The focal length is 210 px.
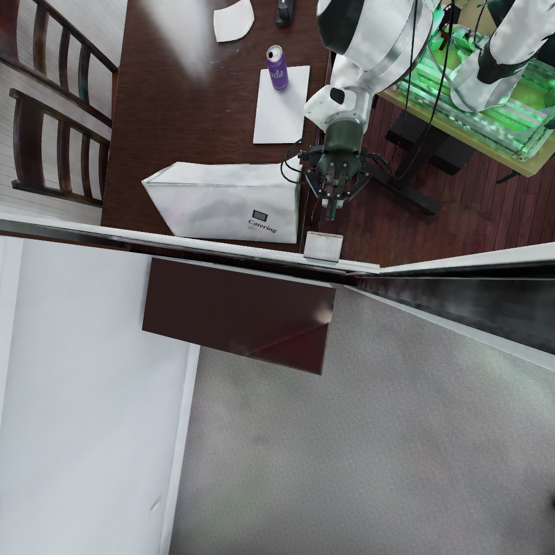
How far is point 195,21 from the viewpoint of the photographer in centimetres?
94.1

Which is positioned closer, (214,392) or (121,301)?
(121,301)

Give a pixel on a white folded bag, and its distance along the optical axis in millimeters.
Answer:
(209, 205), 790 millimeters

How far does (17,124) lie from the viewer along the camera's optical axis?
3.036ft

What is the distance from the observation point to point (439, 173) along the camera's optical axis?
4.662 ft

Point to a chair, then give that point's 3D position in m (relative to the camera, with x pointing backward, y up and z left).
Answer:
[33, 175], at (-0.954, 0.452, 1.085)

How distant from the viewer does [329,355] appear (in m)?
1.56

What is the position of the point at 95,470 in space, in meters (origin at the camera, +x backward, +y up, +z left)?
(-1.017, -0.917, 0.863)

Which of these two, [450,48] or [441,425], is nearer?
[450,48]

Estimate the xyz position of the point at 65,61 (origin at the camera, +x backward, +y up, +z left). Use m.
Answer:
(-1.176, 1.186, 1.162)

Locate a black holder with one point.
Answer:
(286,13)

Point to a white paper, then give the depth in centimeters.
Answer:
(230, 21), 90.5 centimeters

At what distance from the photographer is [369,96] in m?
0.40

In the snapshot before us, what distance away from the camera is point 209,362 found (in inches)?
69.06

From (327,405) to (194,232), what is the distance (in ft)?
4.88

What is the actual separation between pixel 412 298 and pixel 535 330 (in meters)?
0.34

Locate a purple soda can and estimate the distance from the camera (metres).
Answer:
(281, 82), 0.813 metres

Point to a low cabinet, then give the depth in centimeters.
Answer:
(244, 298), 98.7 centimeters

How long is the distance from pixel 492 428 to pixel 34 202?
311.6 cm

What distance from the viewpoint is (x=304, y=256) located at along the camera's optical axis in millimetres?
431

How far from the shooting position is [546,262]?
0.16 metres

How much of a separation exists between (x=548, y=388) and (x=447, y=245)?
1035 mm
